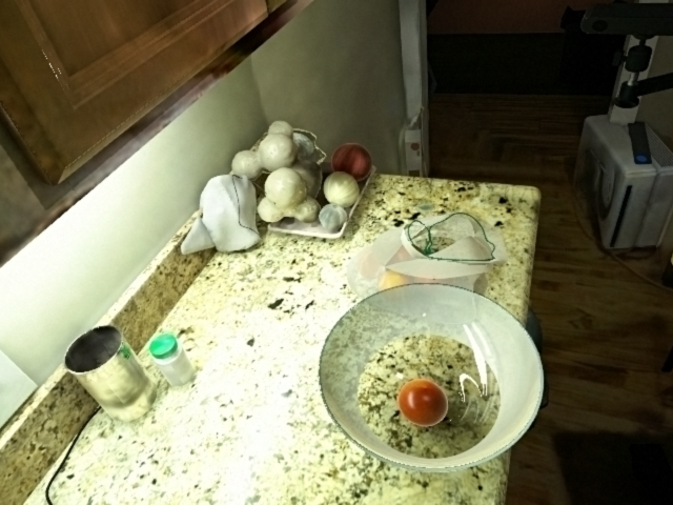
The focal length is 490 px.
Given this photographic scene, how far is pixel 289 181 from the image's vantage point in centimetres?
98.2

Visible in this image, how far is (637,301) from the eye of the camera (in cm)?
191.3

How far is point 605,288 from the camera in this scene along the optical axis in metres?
1.981

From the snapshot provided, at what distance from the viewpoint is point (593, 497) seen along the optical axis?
142.7 centimetres

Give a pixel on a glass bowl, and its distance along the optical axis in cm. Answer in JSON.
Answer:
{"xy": [436, 334], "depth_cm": 77.2}

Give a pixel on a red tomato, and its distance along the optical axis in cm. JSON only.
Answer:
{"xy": [420, 397], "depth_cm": 65.8}

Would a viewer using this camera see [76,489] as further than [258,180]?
No

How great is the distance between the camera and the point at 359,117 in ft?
6.049

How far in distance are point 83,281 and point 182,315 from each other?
0.210 meters

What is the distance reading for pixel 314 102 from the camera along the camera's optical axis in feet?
4.825

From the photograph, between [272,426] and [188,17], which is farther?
[272,426]

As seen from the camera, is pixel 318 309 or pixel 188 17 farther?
pixel 318 309

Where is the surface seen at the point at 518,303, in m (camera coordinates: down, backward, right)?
(0.087, -0.838, 0.311)

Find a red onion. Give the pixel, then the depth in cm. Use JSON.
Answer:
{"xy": [358, 164], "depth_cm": 110.8}

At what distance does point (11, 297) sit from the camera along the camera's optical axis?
66.2cm

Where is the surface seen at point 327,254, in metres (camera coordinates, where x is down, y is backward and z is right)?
(0.003, -1.005, -0.019)

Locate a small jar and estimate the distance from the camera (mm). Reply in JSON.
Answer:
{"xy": [177, 362], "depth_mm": 777}

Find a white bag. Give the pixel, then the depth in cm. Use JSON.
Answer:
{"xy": [447, 263], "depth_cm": 83.2}

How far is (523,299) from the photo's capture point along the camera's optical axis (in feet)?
2.771

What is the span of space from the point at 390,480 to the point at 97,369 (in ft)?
1.421

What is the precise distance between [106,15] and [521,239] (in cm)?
80.6

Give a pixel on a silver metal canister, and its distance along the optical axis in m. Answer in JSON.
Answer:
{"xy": [119, 388], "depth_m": 0.724}

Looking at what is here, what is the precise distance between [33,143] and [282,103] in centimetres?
101.6
